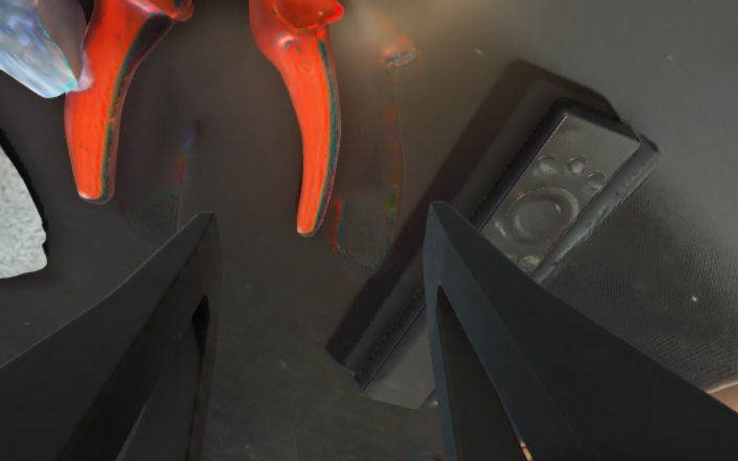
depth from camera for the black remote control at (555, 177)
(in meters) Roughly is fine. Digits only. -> 0.23
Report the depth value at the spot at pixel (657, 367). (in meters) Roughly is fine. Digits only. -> 0.06
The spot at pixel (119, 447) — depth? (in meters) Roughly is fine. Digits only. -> 0.07
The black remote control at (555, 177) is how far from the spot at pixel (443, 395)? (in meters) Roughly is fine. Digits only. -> 0.14
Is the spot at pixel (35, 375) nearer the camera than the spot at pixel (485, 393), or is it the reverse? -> spot at pixel (35, 375)
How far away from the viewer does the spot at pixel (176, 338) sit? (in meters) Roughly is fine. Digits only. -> 0.09
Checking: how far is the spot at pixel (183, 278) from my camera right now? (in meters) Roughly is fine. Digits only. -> 0.09
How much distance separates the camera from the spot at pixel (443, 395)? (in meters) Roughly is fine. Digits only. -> 0.10
